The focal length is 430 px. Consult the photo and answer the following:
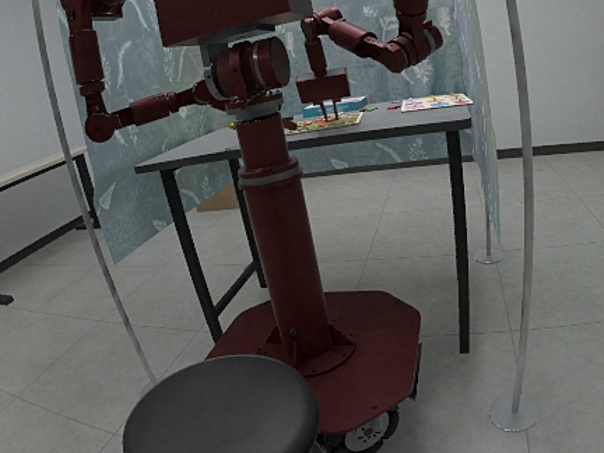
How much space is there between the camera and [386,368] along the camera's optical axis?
94.7cm

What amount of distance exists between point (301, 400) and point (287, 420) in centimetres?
4.4

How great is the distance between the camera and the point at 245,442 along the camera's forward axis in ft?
1.771

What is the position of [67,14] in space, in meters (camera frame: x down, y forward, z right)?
(-0.498, 0.824, -0.567)

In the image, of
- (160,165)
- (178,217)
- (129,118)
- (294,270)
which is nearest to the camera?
(294,270)

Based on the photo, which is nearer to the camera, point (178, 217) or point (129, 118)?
point (129, 118)

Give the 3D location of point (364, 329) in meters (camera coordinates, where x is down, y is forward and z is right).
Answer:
(0.277, 1.113, 0.166)

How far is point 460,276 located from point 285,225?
56.5 cm

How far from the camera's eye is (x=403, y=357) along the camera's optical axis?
971 millimetres

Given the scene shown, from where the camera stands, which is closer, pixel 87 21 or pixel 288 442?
pixel 288 442

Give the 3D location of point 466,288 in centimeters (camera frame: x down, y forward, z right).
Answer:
(18.4, 116.1, 47.3)

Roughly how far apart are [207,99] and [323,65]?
321 mm

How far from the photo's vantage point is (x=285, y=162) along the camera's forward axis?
88.4 cm

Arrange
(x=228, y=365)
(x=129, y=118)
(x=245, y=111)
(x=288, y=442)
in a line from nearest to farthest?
(x=288, y=442)
(x=228, y=365)
(x=245, y=111)
(x=129, y=118)

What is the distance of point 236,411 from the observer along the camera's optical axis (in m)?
0.601

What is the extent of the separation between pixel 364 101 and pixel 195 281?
89.4 cm

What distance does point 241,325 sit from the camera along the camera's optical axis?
1.250 metres

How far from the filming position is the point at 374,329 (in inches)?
43.44

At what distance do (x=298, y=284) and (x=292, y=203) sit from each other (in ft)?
0.615

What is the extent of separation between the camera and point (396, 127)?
998 millimetres

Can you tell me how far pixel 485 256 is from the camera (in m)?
1.763

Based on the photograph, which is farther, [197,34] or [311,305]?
[311,305]

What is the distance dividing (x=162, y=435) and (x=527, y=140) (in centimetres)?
79.9
